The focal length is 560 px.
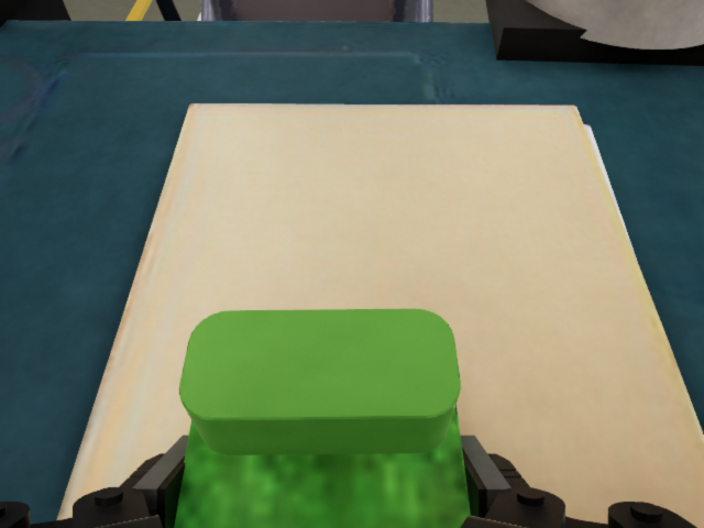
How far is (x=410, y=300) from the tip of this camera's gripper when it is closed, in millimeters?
96

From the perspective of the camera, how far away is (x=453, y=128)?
295 mm

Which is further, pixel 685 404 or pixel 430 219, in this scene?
pixel 430 219

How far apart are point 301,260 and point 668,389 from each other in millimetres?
150

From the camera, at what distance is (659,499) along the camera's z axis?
0.179 meters

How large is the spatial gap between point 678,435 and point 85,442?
205 mm

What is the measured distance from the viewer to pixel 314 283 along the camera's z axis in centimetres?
23.3

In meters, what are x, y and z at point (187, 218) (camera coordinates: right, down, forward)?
(-0.076, -0.021, 0.257)

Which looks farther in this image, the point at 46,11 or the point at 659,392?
the point at 46,11

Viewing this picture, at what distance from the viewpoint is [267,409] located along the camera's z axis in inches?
4.34

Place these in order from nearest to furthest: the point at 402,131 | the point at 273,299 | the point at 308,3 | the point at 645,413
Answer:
the point at 645,413
the point at 273,299
the point at 402,131
the point at 308,3

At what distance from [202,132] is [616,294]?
0.215 m

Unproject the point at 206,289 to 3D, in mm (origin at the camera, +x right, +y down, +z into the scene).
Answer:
(-61, 11, 232)

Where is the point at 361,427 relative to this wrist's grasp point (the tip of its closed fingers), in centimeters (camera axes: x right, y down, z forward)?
(0.8, -2.2, -3.3)

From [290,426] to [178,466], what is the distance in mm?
30

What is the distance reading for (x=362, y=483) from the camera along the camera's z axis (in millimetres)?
120

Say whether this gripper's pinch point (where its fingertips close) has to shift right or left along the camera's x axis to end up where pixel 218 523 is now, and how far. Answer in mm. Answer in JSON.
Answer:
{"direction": "left", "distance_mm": 22}

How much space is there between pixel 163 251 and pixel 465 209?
13.8 cm

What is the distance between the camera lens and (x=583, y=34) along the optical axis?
1.086 feet

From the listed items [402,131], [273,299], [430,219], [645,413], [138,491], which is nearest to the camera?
[138,491]

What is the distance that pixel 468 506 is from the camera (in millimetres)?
117

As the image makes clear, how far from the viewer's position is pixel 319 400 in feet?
0.366

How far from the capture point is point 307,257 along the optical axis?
0.242m

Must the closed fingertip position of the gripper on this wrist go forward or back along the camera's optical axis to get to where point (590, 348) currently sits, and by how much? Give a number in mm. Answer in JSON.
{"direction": "forward", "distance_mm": 68}

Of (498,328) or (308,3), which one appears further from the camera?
(308,3)

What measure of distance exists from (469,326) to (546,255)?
0.170ft

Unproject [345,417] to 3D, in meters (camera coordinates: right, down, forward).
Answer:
(-0.001, 0.030, 0.109)
